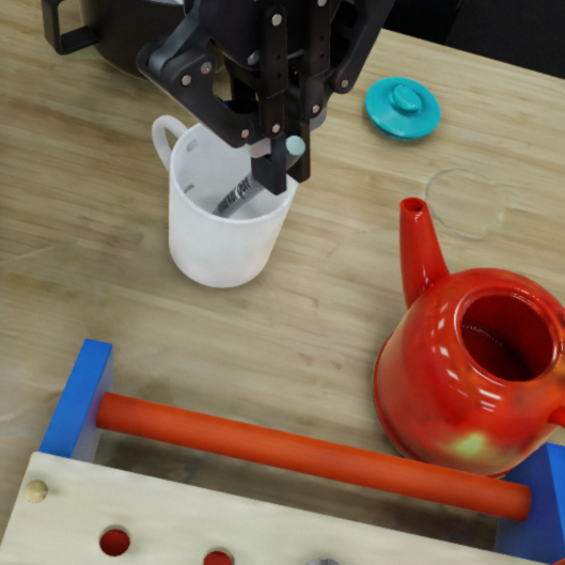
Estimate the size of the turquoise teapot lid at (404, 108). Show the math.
True size ≈ 5.6 cm
Edge pixels: (365, 108), (439, 108)
Apparent size = 439 - 365 = 74 px
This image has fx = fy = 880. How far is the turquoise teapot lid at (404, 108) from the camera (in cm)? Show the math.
Depth = focal length · true size / apparent size = 880 · 5.6 / 74 = 66.6 cm
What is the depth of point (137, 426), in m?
0.42
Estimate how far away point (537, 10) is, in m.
1.96
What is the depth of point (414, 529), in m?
0.49
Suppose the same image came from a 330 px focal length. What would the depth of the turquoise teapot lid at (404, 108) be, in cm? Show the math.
Depth = focal length · true size / apparent size = 330 · 5.6 / 74 = 25.0 cm
